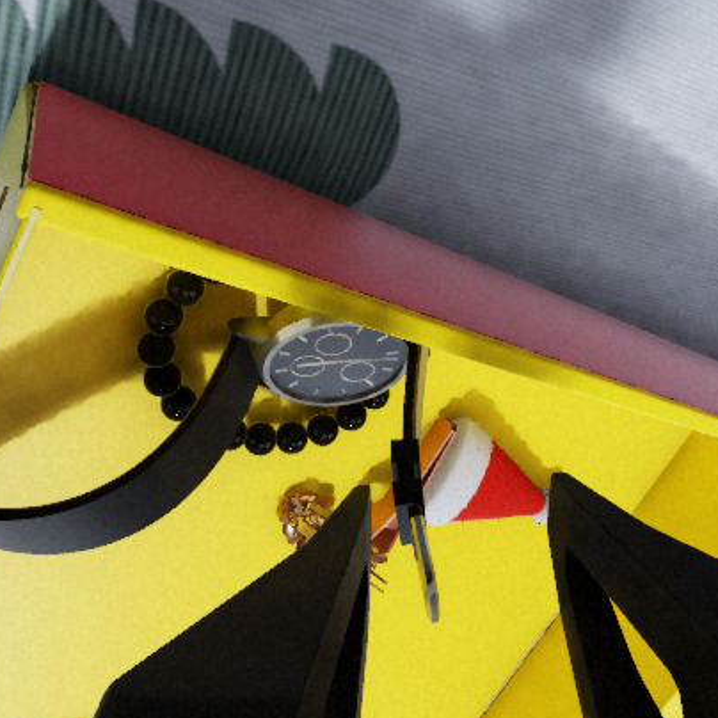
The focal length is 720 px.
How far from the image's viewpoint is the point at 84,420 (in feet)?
0.626

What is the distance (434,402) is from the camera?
0.229 m

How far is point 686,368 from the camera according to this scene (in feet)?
0.739

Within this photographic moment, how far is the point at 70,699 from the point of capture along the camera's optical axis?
0.812 feet

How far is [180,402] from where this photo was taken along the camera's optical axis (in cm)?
18.7

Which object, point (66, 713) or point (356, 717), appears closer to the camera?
point (356, 717)

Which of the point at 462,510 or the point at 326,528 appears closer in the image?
the point at 326,528

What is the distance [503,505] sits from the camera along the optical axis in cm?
24.8

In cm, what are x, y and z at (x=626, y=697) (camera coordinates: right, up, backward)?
(4.2, -5.2, -11.8)

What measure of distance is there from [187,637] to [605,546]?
60mm

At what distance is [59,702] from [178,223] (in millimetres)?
193

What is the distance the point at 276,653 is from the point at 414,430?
8.3 centimetres

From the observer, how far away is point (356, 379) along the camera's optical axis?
0.630ft

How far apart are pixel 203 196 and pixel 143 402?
0.078 meters

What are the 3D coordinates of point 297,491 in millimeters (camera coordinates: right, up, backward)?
(-18, -39, -228)

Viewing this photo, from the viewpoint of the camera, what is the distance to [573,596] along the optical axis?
0.423 feet

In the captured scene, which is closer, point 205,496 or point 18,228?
point 18,228
